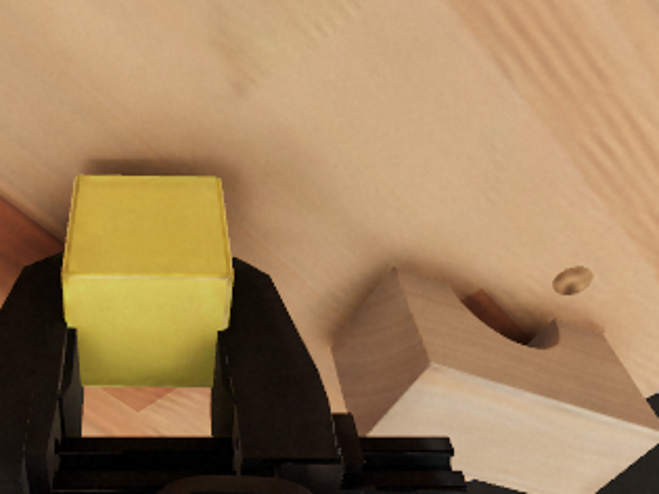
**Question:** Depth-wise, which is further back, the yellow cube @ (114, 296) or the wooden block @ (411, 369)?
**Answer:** The wooden block

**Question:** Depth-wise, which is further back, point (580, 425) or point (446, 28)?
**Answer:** Point (580, 425)

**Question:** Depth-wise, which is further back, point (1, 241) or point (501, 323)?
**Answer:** Point (501, 323)

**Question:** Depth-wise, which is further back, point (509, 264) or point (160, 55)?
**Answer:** Point (509, 264)

